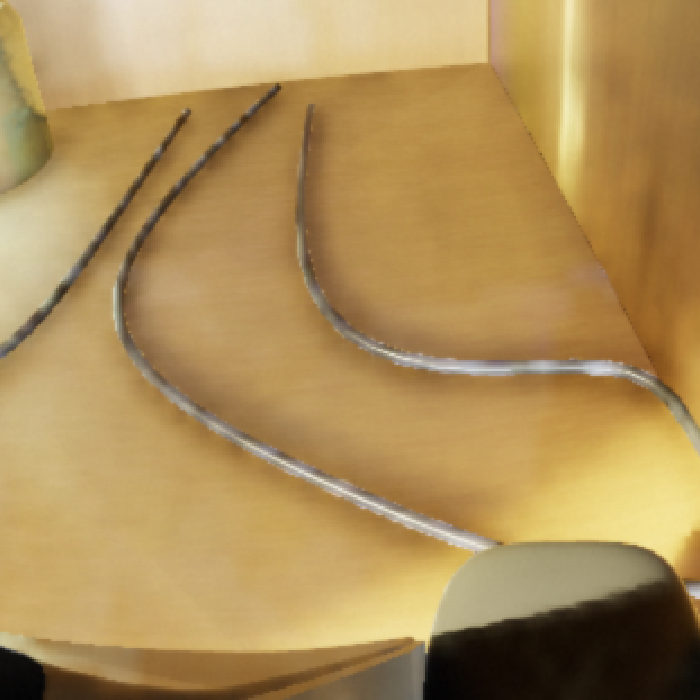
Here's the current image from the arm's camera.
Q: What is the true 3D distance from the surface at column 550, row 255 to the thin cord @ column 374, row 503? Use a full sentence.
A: The straight-line distance between the surface at column 550, row 255 and the thin cord @ column 374, row 503 is 98 mm.
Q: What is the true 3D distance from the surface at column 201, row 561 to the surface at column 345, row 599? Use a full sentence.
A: The straight-line distance between the surface at column 201, row 561 and the surface at column 345, row 599 is 31 mm.
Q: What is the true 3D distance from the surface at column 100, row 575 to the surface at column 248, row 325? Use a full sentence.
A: The straight-line distance between the surface at column 100, row 575 and the surface at column 248, row 325 is 81 mm.
